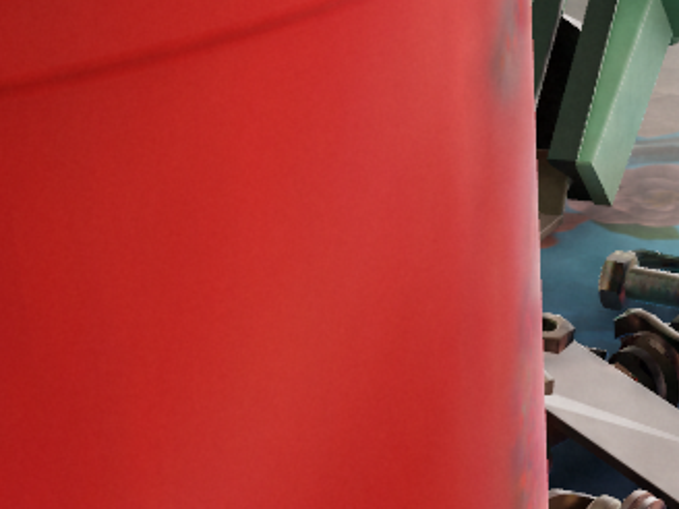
Query: How far is the curved metal hardware located at 630,321 from where the picture was taken? Measure in centimetres. Digits only.
Result: 42.6
Query: For my depth test, please say which of the large metal bolt located at 615,280 and point 81,50 is the farther object.
Result: large metal bolt located at 615,280
Query: How far off is point 363,400 from whoever took this picture? Measure in centimetres. Digits only.
Result: 15.9
Query: Point 305,243: less than 10 centimetres from camera?
Result: No.
Query: Depth reading at point 208,352? Measure in centimetres. Digits only.
Result: 14.8
Query: Ranking point 516,344 and point 588,226 by distance from the camera, which comes out farther?
Result: point 588,226
Query: How much distance separates the camera from point 439,400? Measure in centimetres. Digits only.
Result: 16.7
